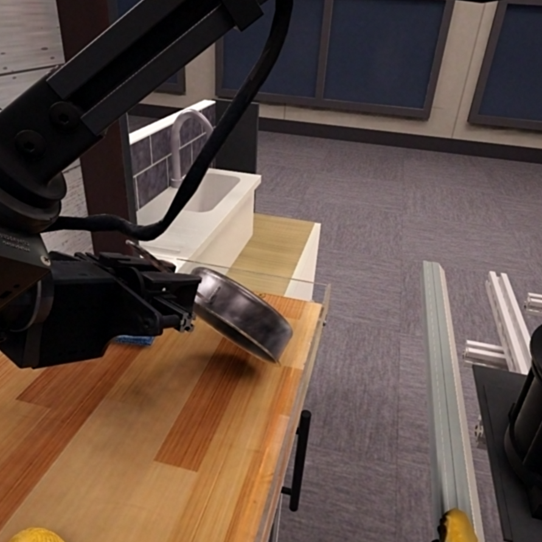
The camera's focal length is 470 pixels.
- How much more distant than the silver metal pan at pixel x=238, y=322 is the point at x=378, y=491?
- 657 mm
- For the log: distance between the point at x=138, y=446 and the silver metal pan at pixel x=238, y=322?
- 108 mm
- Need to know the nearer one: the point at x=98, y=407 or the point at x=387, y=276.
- the point at x=98, y=407
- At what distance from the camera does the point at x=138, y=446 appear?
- 318 mm
